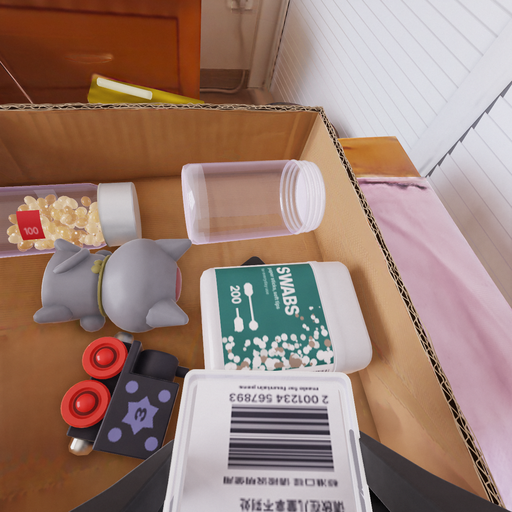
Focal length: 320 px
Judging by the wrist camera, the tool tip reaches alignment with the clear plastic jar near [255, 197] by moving up.
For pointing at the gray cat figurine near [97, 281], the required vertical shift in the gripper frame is up.
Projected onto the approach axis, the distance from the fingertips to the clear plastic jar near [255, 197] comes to 4.3 inches.
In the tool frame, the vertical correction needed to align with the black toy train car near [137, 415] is 0.7 inches down.
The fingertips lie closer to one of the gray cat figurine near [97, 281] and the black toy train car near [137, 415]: the black toy train car.
